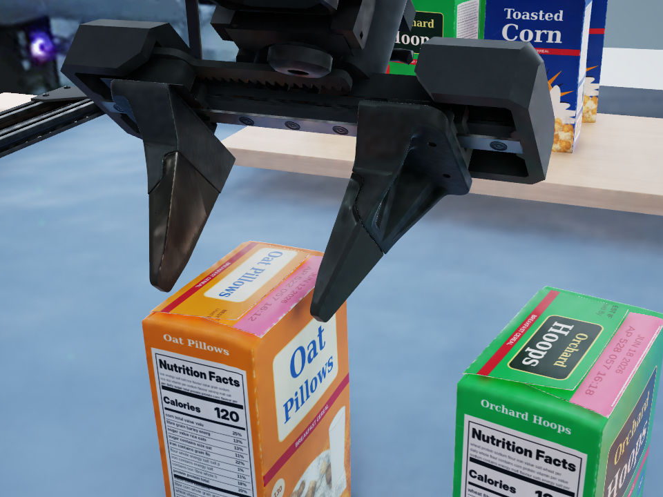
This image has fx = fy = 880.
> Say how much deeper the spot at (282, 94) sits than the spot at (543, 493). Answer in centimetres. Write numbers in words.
Eight centimetres.
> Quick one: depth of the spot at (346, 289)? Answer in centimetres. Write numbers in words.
Thirty-one centimetres.
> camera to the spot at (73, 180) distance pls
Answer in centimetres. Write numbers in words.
Seventy-nine centimetres.
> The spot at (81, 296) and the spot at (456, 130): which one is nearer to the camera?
The spot at (456, 130).
